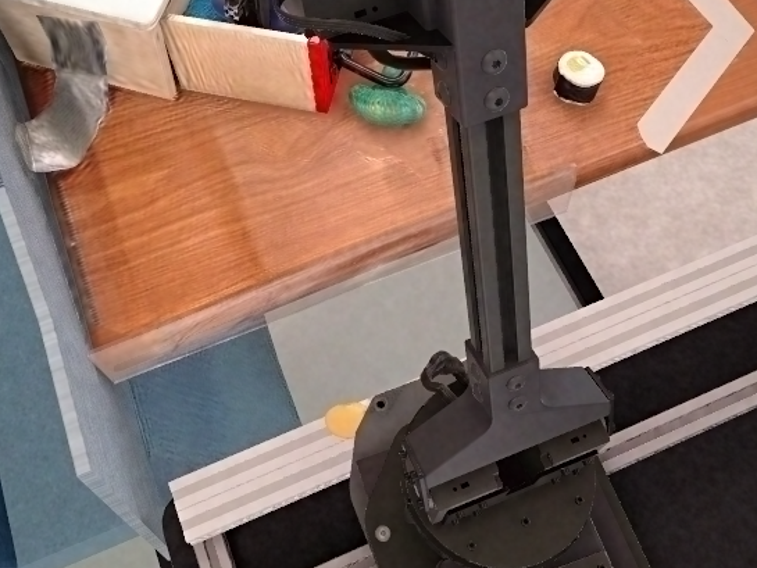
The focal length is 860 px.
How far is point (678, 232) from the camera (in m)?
1.324
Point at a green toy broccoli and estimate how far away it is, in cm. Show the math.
Pixel: (375, 99)
Endpoints: (351, 103), (426, 107)
Size in the image = √((426 − 351)² + (107 − 103)²) = 75 px
Physical size ≈ 5.6 cm
Depth = focal length × physical size / size in the image = 860 × 5.6 / 75 = 64.2 cm
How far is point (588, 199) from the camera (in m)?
1.359
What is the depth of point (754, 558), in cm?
54.1
